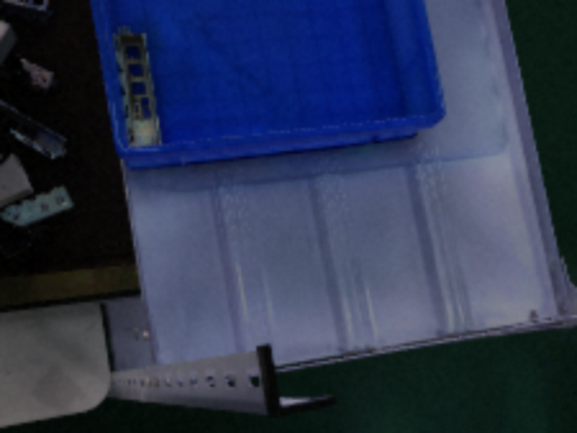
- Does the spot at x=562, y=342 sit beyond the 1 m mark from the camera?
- Yep
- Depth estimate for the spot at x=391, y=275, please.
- Around 0.807 m
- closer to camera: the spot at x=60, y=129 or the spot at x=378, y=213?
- The spot at x=378, y=213
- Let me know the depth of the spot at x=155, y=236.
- Around 0.763 m
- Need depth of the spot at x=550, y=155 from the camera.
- Around 2.218 m
